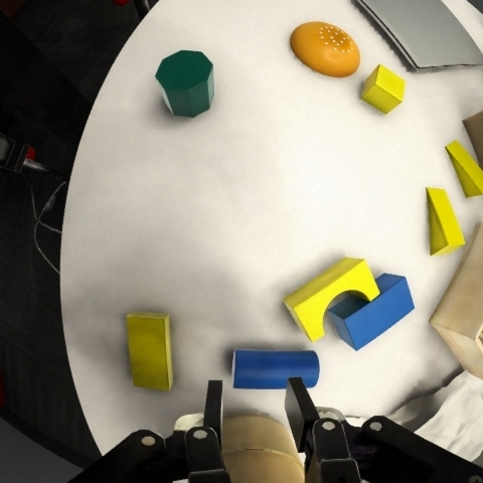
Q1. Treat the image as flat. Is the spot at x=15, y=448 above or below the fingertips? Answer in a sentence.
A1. In the image, the spot at x=15, y=448 is below the fingertips.

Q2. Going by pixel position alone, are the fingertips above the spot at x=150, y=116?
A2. No.

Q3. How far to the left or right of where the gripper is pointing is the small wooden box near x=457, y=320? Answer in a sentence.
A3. That's 0.188 m right.

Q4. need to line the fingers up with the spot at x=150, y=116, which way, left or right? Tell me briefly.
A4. Hmm, left.

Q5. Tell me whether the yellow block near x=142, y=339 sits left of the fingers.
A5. yes

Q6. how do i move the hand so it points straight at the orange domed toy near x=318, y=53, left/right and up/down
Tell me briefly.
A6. 0.065 m right and 0.242 m up, roughly.

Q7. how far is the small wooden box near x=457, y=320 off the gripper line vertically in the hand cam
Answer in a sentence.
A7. You need 0.009 m up.

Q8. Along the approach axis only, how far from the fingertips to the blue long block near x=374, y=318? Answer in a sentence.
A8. That'd be 0.038 m.

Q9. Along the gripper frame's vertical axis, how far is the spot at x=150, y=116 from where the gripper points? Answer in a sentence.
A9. It's 0.179 m up.

